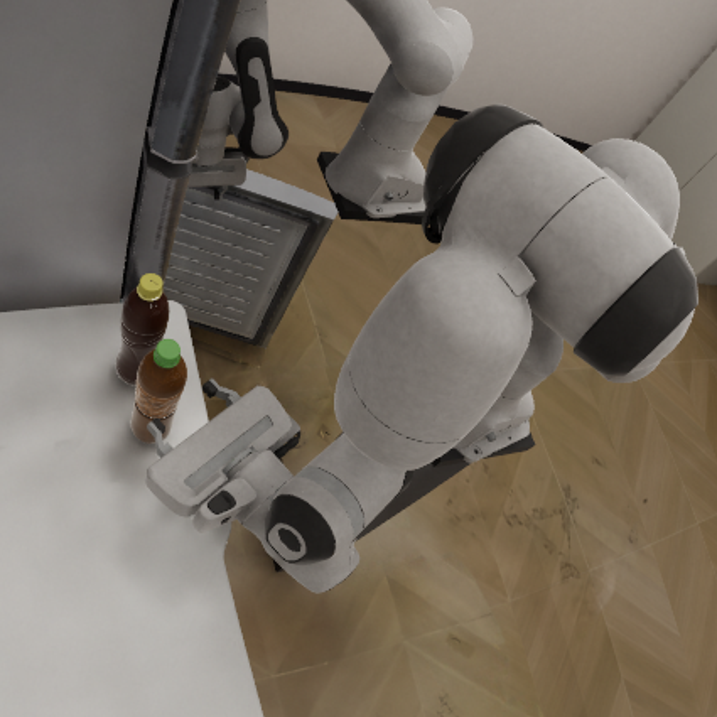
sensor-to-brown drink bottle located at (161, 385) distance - 69.6 centimetres
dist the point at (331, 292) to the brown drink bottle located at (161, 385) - 147.3 centimetres
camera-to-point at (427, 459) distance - 44.4 centimetres
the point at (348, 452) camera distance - 65.0 centimetres
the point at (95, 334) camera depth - 88.6 centimetres
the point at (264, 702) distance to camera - 133.3 centimetres
